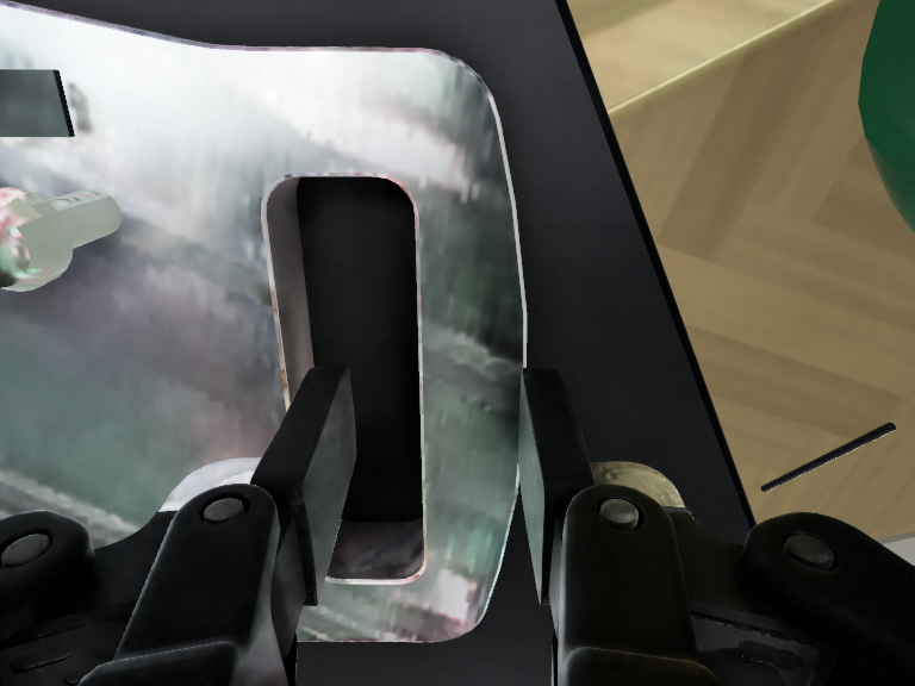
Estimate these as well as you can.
Q1. Quick check: fingertips to point (698, 436), along the approach axis, how far? Answer in inches. Just the number.
A1. 0.8

Q2. How far left/right must the TCP travel to sit in line with point (103, 16)? Answer in inches. Just the number. Use signs: + is right.
A2. -2.4

Q3. Is point (546, 356) left or right of the robot hand?
A3. right

Q4. What planar move lines the claw up with point (698, 436), no forward motion? Answer in inches. Just the number. Count right and up as positive.
A4. (+2.4, -0.8)

Q5. Going 2.2 inches along the direction the fingers point: short of point (103, 16) still? Answer yes or no.
A5. no

Q6. Camera-to-point (546, 356) range? Answer in inches. Just the number.
A6. 5.2

